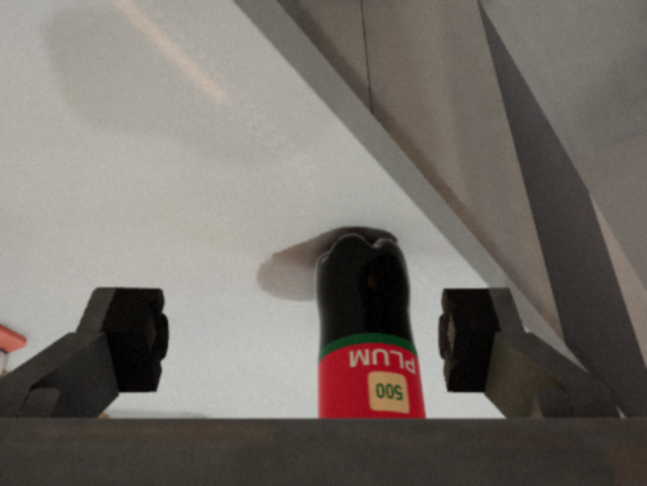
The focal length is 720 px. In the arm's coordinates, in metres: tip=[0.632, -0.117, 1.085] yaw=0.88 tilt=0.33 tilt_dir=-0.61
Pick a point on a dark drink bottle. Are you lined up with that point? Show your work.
Dark drink bottle: at (353, 309)
Where the gripper would land: above the image
Gap right in the image ~ 0.027 m
Gap up in the image ~ -0.228 m
Image right, in the arm's axes = (cos(yaw), sin(yaw)) = (cos(0.88), sin(0.88)) = (0.637, 0.771)
Image up, in the arm's axes = (-sin(yaw), cos(yaw)) = (-0.771, 0.637)
Move = gap right * image right + gap up * image up = 0.027 * (0.637, 0.771) + (-0.228) * (-0.771, 0.637) = (0.193, -0.124) m
Goal = tip + move = (0.632, -0.117) + (0.193, -0.124) = (0.825, -0.241) m
Distance to move = sqrt(0.193**2 + (-0.124)**2) = 0.229 m
Lined up (within 0.02 m)? 0.229 >= 0.02, so no
